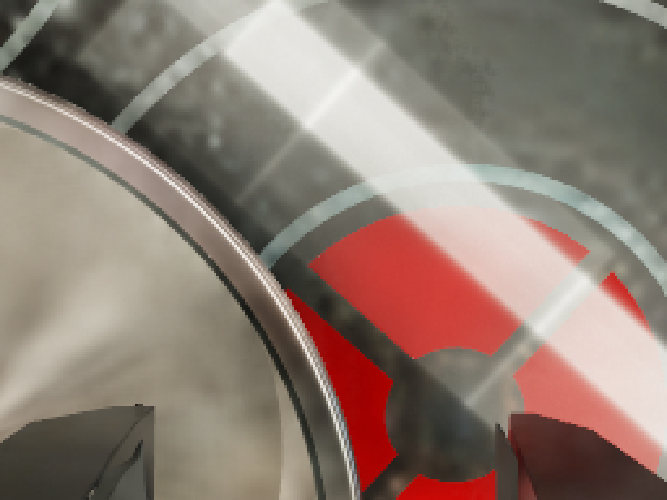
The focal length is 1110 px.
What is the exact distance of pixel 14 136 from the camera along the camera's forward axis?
128mm

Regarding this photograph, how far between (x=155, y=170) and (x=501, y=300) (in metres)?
0.050

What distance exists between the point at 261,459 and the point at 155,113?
0.043m

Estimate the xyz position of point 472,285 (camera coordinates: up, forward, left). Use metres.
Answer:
(-0.004, 0.132, -0.017)

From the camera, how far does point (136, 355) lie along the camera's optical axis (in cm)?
13.3

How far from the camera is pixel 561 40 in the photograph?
127mm

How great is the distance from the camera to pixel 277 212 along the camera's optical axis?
0.428 feet

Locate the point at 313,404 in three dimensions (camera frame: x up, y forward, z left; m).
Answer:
(-0.014, 0.105, 0.002)

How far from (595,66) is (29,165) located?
0.218 ft

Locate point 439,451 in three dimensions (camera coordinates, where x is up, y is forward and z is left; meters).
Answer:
(-0.024, 0.136, -0.013)

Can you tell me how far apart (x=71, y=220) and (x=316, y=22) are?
3.7 centimetres

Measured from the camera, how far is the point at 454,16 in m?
0.126

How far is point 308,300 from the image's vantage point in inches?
5.21

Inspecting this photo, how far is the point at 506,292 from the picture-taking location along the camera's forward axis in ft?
0.434

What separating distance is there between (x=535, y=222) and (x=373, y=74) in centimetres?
2.6

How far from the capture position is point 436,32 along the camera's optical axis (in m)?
0.126

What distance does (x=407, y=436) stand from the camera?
136 millimetres
